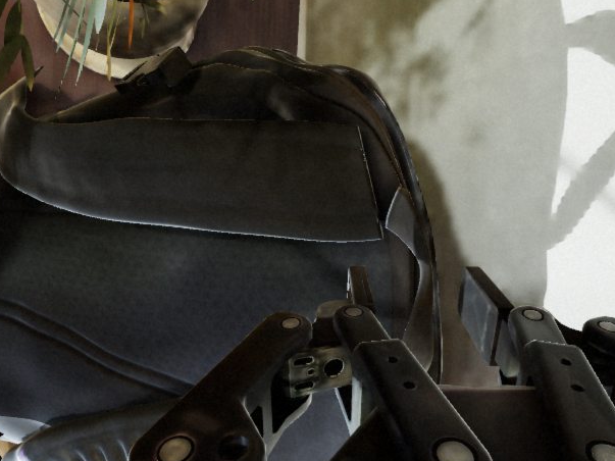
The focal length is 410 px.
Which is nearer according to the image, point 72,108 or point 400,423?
point 400,423

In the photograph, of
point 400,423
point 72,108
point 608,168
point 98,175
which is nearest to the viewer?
point 400,423

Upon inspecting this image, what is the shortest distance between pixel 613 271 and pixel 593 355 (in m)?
0.099

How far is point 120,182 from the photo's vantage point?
0.235 m

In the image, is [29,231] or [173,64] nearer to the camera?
[173,64]

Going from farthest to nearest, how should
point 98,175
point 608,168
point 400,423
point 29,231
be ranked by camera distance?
point 29,231
point 98,175
point 608,168
point 400,423

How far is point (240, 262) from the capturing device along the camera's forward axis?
25.6 cm

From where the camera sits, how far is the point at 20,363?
29.4 cm

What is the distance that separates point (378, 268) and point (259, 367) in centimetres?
11.6

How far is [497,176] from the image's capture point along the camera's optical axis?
0.249 metres

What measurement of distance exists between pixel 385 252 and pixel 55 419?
262mm

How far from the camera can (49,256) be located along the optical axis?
0.297 m

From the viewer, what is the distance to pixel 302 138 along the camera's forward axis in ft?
0.662

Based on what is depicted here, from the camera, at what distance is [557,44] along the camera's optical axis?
0.703 ft

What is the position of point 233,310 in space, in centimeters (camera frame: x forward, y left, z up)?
(25.4, 4.5, -4.9)

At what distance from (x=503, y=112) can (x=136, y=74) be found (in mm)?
242

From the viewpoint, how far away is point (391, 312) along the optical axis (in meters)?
0.200

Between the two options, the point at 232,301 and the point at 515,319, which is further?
the point at 232,301

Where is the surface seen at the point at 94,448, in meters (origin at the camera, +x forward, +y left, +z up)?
(0.270, 0.137, -0.141)

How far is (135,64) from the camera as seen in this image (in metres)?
0.487

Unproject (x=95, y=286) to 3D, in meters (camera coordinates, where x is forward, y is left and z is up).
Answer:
(0.284, 0.142, -0.038)

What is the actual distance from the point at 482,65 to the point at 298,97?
130 millimetres

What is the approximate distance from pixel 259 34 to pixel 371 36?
19.4cm
